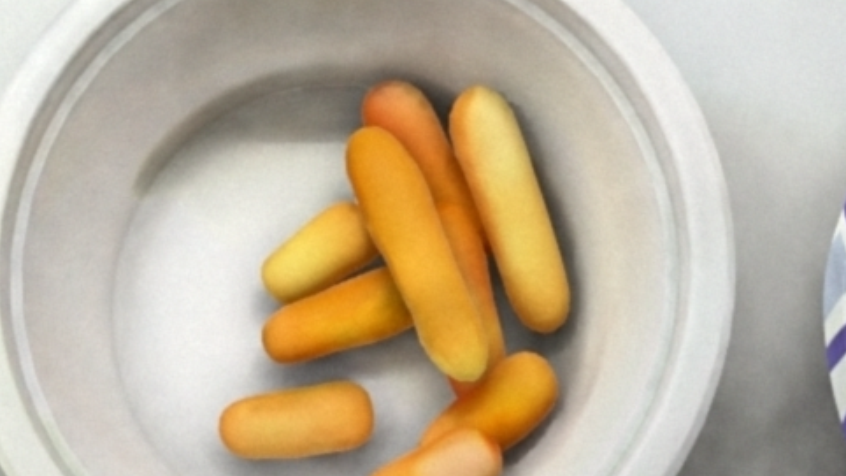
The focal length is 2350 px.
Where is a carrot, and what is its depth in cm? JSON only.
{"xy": [478, 109], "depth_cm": 50.2}
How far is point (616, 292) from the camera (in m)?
0.493
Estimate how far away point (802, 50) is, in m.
0.536
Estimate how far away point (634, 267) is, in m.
0.486
